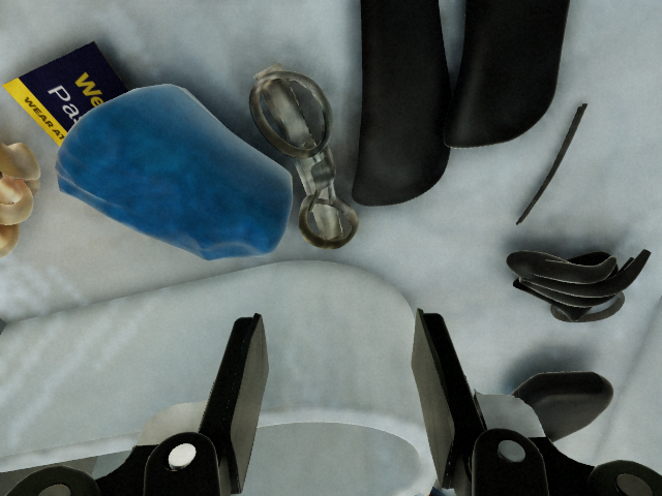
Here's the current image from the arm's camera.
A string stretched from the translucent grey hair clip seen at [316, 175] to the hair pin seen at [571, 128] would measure 9 cm.
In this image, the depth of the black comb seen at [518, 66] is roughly 13 cm.
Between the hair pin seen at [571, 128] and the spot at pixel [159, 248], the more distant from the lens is the spot at pixel [159, 248].
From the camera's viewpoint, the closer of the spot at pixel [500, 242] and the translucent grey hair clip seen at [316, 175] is the translucent grey hair clip seen at [316, 175].
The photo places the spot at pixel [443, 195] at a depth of 17 cm.
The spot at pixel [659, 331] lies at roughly 23 cm from the camera.
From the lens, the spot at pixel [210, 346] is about 17 cm away.
